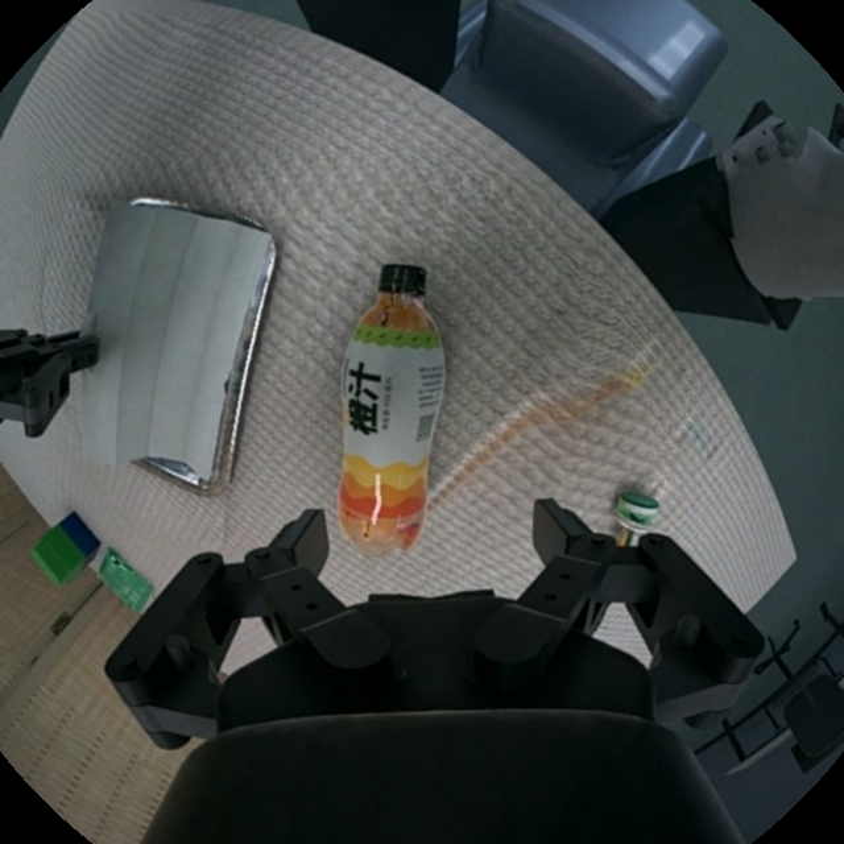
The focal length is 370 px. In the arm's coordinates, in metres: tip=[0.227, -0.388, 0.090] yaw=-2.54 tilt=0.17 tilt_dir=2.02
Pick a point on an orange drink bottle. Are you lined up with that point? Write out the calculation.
Orange drink bottle: at (372, 496)
Going straight down, the gripper lands at: (430, 435)
Gap right in the picture ≈ -0.039 m
Gap up in the picture ≈ -0.036 m
Picture right, in the arm's axes = (cos(yaw), sin(yaw)) = (cos(-2.54), sin(-2.54)) = (-0.824, -0.566)
Picture up, in the arm's axes = (-sin(yaw), cos(yaw)) = (0.566, -0.824)
Move = gap right · picture right + gap up · picture up = -0.039 · (-0.824, -0.566) + (-0.036) · (0.566, -0.824) = (0.012, 0.052) m
New position = tip + move = (0.227, -0.388) + (0.012, 0.052) = (0.239, -0.336) m
Distance to move = √(0.012² + 0.052²) = 0.053 m
Lined up (within 0.02 m)? 0.053 ≥ 0.02, so no
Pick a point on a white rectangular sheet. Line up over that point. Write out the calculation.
White rectangular sheet: at (162, 286)
Going straight down, the gripper lands at: (430, 435)
Gap right in the picture ≈ -0.196 m
Gap up in the picture ≈ 0.123 m
Picture right, in the arm's axes = (cos(yaw), sin(yaw)) = (cos(-2.54), sin(-2.54)) = (-0.824, -0.566)
Picture up, in the arm's axes = (-sin(yaw), cos(yaw)) = (0.566, -0.824)
Move = gap right · picture right + gap up · picture up = -0.196 · (-0.824, -0.566) + 0.123 · (0.566, -0.824) = (0.231, 0.010) m
New position = tip + move = (0.227, -0.388) + (0.231, 0.010) = (0.458, -0.378) m
Distance to move = √(0.231² + 0.010²) = 0.231 m
Lined up to begin with (within 0.02 m)? 0.231 ≥ 0.02, so no
